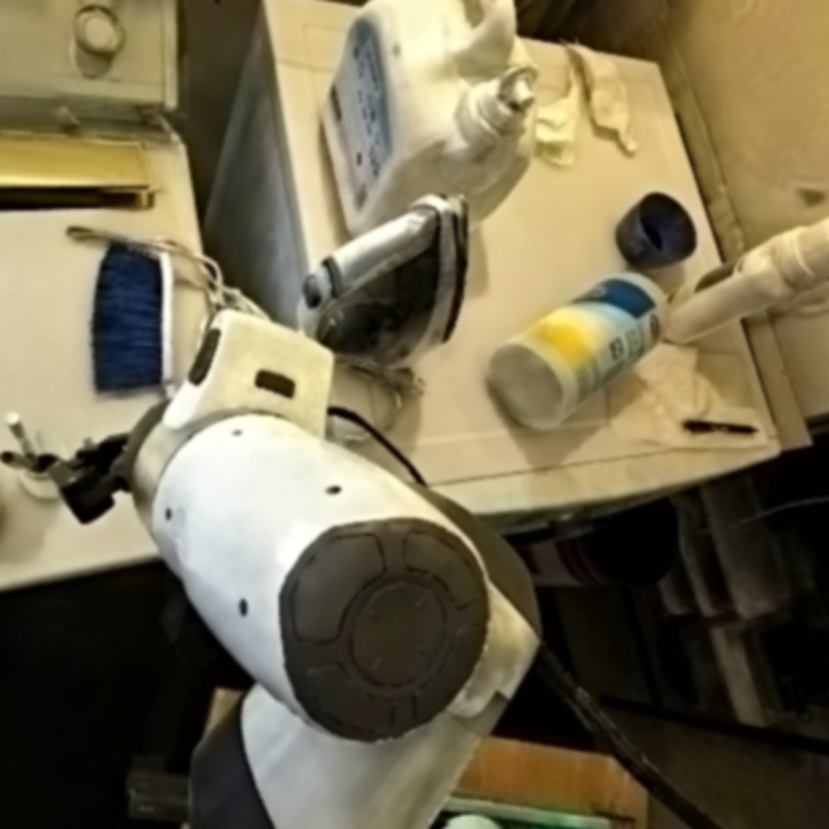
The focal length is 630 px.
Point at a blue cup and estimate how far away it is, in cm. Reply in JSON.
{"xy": [681, 247], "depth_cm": 90.4}
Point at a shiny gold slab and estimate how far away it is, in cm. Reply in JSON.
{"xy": [85, 155], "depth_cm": 71.9}
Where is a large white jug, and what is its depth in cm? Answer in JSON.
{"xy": [430, 103], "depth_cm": 58.3}
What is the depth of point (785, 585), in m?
1.458
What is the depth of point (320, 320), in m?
0.579
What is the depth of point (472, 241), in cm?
80.4
